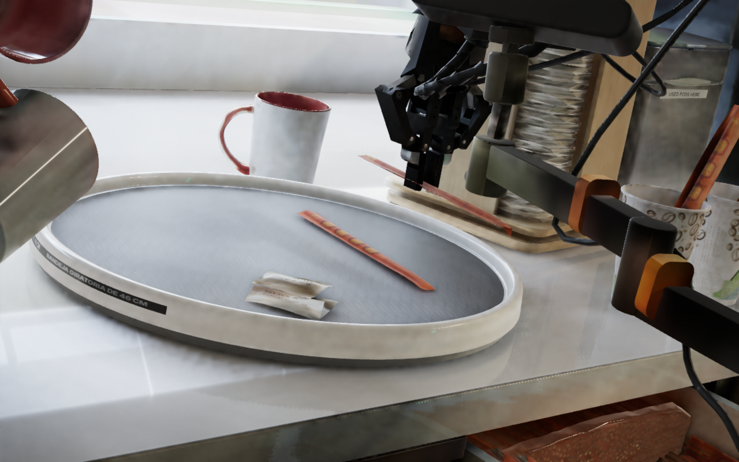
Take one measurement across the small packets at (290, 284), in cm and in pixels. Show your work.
Actual size ≈ 5.8 cm
Edges: (259, 278), (322, 291)
Apparent size = √((322 − 259)² + (291 − 278)²) = 64 px
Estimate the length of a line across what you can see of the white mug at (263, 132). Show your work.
Actual size ≈ 11.9 cm
Edges: (218, 126), (322, 141)
Apparent size = √((322 − 218)² + (141 − 126)²) = 105 px
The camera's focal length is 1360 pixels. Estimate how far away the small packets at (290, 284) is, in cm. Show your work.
Depth = focal length × actual size ÷ apparent size = 1360 × 5.8 ÷ 64 = 123.2 cm
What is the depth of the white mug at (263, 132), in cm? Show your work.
Depth = focal length × actual size ÷ apparent size = 1360 × 11.9 ÷ 105 = 154.1 cm
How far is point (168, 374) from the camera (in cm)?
100.4
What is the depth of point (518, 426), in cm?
124.8
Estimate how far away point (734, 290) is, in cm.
142.8
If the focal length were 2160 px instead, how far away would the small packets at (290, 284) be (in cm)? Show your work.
Depth = focal length × actual size ÷ apparent size = 2160 × 5.8 ÷ 64 = 195.8 cm
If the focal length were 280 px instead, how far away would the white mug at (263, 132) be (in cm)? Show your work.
Depth = focal length × actual size ÷ apparent size = 280 × 11.9 ÷ 105 = 31.7 cm
